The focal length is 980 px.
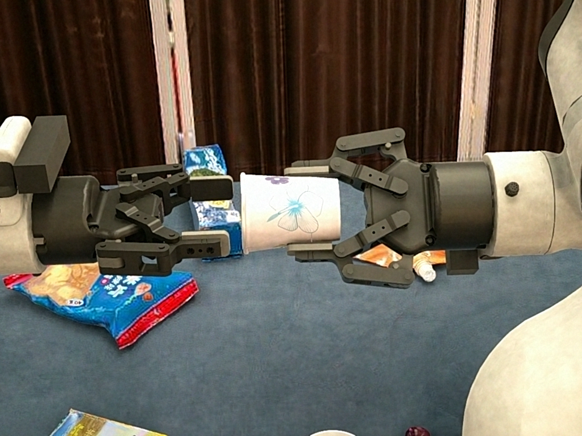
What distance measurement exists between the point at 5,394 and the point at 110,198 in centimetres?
26.2

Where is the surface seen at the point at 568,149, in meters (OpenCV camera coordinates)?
(0.216, -0.053, 0.762)

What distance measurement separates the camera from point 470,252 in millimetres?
875

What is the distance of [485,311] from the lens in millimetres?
1061

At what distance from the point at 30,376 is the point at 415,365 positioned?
389 millimetres

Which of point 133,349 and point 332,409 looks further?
point 133,349

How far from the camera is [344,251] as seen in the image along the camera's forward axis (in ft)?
2.656

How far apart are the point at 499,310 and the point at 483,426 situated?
2.290 feet

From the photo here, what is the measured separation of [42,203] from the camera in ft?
2.619

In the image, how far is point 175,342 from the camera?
1.030 meters

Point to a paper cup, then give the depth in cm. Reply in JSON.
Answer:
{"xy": [265, 207], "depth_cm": 79.7}

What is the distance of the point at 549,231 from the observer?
79.5 centimetres

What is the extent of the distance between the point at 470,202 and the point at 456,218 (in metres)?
0.018

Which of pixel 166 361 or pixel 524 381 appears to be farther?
pixel 166 361

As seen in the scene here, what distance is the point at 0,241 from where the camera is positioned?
79.2 centimetres

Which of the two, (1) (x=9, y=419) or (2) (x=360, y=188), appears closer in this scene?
(2) (x=360, y=188)

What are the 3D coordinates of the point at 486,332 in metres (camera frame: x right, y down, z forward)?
(0.206, 0.121, 1.028)

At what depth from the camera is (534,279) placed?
111.0cm
